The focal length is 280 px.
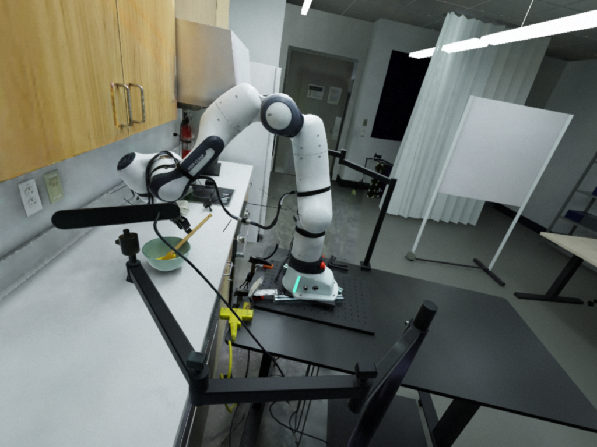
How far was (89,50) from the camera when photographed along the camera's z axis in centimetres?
60.0

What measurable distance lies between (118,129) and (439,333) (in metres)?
1.26

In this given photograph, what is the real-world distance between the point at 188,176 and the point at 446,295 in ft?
3.98

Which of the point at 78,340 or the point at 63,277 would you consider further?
the point at 63,277

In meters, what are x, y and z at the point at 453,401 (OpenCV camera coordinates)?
(0.752, 0.865, 1.351)

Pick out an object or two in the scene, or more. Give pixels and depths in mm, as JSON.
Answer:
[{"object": "extinguisher", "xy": [186, 131], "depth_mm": 2171}]

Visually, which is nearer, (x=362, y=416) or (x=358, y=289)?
(x=362, y=416)

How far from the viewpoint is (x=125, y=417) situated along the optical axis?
60.9cm

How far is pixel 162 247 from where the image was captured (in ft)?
3.64

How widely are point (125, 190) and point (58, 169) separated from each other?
1.607ft

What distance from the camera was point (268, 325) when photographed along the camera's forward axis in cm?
95.0

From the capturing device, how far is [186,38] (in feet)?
3.58

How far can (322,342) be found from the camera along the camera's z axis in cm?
92.7

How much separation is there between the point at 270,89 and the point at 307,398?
2.45 m

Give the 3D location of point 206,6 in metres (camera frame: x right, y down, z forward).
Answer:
(-0.479, -1.136, 1.451)

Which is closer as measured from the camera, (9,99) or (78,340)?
(9,99)

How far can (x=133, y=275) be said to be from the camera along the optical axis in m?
0.47

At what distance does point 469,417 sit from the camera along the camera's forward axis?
1.28 m
